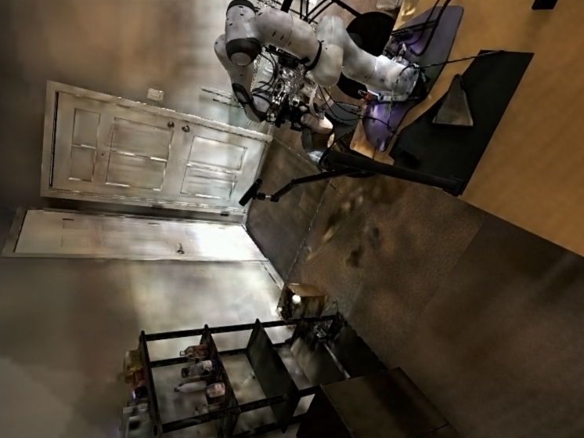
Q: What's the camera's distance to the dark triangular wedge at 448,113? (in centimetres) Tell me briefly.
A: The distance from the camera to the dark triangular wedge at 448,113 is 122 centimeters.
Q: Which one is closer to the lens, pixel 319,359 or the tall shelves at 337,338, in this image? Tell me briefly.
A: Of pixel 319,359 and the tall shelves at 337,338, the shallower in depth is pixel 319,359.
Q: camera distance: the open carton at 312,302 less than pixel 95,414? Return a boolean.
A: false
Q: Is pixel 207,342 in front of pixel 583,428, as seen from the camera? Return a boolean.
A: false
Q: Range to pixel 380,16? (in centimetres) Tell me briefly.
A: Pixel 380,16 sits 196 centimeters from the camera.
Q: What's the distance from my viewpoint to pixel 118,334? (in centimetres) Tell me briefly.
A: Pixel 118,334 sits 221 centimeters from the camera.
